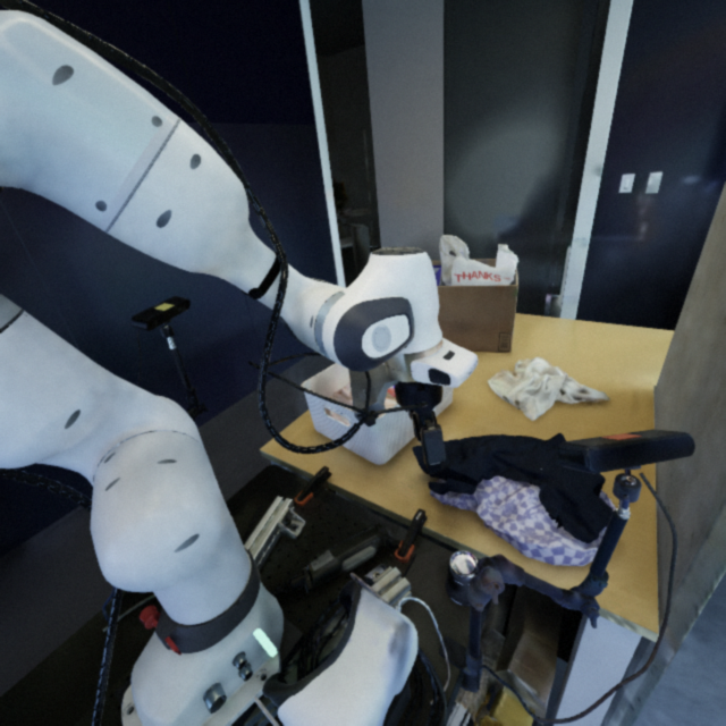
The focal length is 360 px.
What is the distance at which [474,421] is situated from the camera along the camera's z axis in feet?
3.458

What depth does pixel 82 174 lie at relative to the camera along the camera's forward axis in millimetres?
245

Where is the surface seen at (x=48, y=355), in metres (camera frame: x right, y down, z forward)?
(-0.252, -0.006, 0.292)

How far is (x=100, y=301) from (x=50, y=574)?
4.265ft

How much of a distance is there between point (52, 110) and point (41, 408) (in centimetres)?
20.8

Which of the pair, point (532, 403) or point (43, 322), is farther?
point (43, 322)

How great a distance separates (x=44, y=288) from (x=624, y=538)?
7.600 feet

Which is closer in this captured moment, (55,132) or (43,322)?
(55,132)

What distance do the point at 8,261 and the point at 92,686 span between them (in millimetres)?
1765

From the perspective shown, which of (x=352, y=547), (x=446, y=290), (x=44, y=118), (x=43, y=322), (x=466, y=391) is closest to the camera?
(x=44, y=118)

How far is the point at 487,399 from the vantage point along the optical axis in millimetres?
1140

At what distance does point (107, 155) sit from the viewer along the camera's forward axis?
24.4 centimetres

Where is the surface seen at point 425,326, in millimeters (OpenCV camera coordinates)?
(82, -48, 475)

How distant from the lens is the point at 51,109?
225mm

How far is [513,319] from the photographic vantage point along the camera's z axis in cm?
131.5

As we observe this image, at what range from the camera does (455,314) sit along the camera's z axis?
137.3 centimetres

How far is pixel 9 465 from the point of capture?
29.3 centimetres
